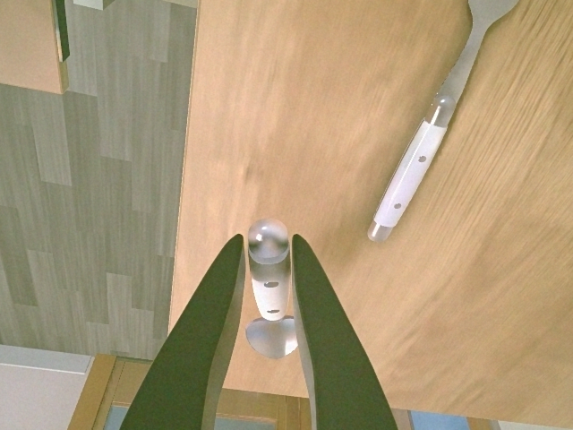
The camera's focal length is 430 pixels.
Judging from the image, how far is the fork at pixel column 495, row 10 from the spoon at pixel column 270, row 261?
Roughly 153mm

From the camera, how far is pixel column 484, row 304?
Roughly 326mm

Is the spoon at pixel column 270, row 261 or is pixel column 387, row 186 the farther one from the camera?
Pixel column 387, row 186

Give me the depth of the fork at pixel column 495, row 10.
Roughly 193mm

